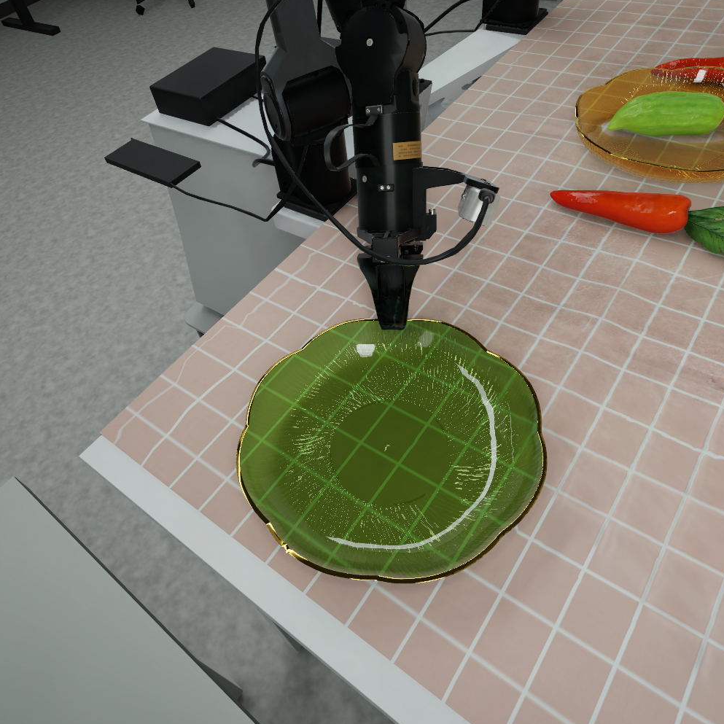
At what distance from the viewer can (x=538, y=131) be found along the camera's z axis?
0.775 meters

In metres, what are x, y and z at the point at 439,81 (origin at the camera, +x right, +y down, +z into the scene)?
(0.144, -0.533, 1.056)

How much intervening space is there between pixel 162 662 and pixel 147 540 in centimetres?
94.2

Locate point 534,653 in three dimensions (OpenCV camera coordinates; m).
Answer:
(0.114, 0.194, 0.379)

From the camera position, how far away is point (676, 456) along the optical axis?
46.0 cm

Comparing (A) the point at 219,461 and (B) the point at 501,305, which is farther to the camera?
(B) the point at 501,305

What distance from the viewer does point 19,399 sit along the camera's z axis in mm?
1556

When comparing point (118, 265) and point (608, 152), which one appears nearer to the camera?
point (608, 152)

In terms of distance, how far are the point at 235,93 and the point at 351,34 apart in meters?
0.814

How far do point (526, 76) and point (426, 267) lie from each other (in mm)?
467

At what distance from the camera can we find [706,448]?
1.514ft

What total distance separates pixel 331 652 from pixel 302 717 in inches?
30.25

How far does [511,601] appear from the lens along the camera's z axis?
40.0 centimetres

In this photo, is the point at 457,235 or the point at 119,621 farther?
the point at 457,235

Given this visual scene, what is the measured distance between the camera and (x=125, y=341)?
1.664 m

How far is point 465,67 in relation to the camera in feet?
3.392

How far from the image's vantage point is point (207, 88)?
108.6 centimetres
